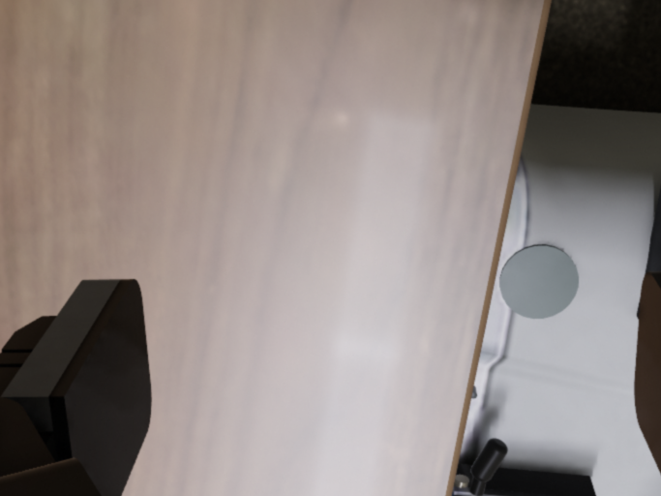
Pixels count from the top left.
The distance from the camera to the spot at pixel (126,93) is 32.0 cm.
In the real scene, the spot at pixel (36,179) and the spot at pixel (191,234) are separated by 4.6 cm, point to point.
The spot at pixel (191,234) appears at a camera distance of 33.4 cm.
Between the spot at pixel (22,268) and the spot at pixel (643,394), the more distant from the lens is the spot at pixel (22,268).
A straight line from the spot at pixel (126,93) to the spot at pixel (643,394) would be 20.6 cm long.
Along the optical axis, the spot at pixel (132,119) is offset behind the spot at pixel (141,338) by 16.9 cm.
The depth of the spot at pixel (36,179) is 33.0 cm.
